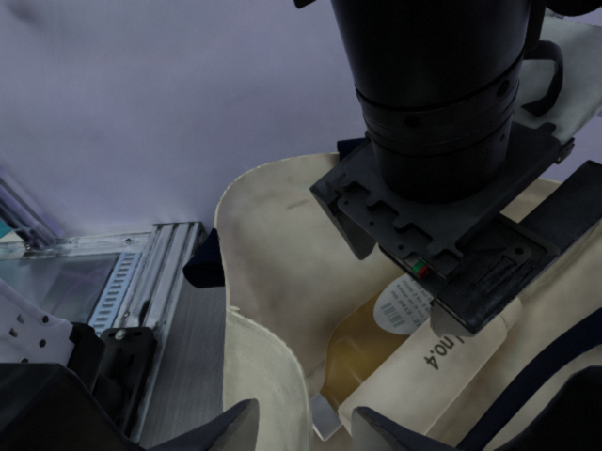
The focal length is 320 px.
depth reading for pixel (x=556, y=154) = 14.3 cm
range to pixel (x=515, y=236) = 14.5 cm
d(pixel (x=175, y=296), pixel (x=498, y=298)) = 46.0 cm
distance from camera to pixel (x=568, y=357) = 19.0 cm
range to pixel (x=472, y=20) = 8.2 cm
